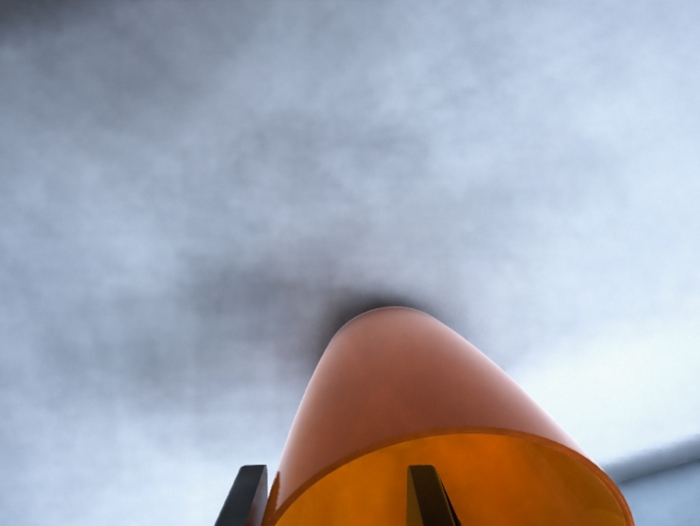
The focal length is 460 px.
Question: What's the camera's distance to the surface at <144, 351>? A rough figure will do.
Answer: 16 cm

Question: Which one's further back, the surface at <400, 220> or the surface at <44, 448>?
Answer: the surface at <44, 448>

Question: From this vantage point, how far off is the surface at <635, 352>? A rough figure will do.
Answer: 17 cm

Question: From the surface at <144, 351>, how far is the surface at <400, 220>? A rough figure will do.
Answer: 10 cm

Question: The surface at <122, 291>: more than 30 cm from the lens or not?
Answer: no

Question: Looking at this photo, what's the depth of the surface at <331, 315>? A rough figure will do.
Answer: 16 cm

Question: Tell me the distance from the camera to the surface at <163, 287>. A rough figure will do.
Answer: 15 cm

